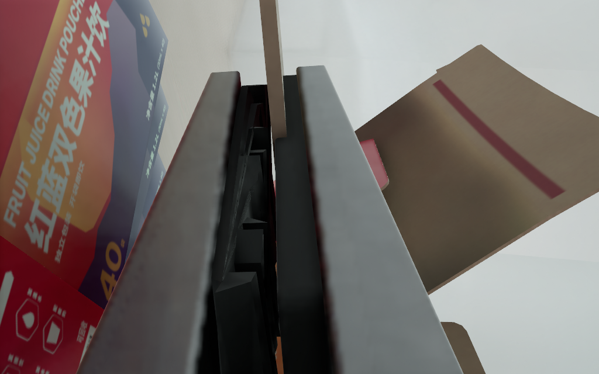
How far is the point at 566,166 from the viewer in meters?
0.261

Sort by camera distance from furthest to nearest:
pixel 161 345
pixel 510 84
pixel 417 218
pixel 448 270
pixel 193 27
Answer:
pixel 193 27
pixel 510 84
pixel 417 218
pixel 448 270
pixel 161 345

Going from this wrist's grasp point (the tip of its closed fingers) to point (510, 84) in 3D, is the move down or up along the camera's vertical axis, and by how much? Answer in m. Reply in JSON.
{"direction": "up", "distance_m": 0.054}

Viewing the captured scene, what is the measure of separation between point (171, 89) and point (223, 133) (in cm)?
54.4

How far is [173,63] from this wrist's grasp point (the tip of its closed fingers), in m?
0.534

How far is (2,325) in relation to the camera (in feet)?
0.881

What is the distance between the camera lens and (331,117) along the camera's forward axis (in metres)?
0.065

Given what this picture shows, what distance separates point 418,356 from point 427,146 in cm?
34.3

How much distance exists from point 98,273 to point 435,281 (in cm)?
19.8

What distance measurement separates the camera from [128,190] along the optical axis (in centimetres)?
39.6

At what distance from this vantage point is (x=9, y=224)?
0.898ft

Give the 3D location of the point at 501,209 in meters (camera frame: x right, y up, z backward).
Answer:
(0.086, -0.010, -0.264)

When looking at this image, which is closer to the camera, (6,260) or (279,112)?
(279,112)

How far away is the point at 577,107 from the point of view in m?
0.301

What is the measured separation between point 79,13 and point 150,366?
1.130ft

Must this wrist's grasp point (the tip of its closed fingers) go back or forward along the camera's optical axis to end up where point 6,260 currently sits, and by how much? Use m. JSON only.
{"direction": "forward", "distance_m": 0.185}

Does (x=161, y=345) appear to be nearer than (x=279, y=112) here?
Yes

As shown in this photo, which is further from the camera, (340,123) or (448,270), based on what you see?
(448,270)

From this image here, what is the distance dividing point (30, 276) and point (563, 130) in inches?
10.17

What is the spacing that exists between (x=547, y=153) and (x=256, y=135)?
246 millimetres

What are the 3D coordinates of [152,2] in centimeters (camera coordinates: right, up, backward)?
(-12.8, 16.1, -53.8)

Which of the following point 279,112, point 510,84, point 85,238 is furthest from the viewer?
point 510,84

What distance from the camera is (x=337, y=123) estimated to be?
64 mm

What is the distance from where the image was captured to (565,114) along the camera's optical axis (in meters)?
0.302

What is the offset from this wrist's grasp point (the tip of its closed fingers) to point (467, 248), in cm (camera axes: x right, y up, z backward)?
(7.3, -3.2, -16.9)

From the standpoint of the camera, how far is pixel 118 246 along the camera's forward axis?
0.377m

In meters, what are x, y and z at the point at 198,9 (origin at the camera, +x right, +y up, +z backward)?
(-0.111, 0.196, -0.682)
